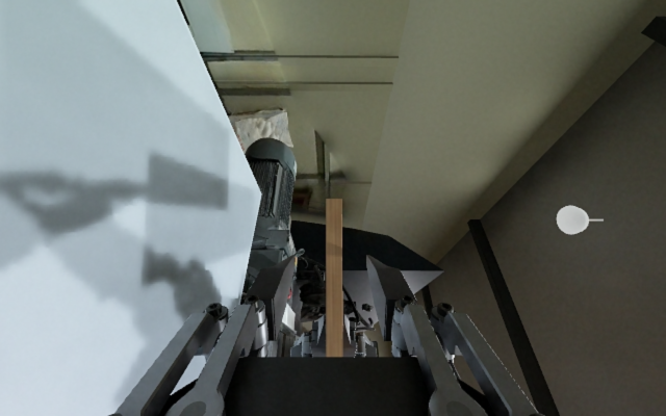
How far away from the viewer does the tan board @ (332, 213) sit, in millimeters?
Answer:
165 millimetres
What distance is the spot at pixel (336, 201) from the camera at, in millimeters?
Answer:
166 millimetres
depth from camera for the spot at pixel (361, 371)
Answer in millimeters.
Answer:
62 millimetres
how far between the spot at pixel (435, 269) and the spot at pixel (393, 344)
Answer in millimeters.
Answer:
1104 millimetres
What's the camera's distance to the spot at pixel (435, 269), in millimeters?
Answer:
1079 millimetres
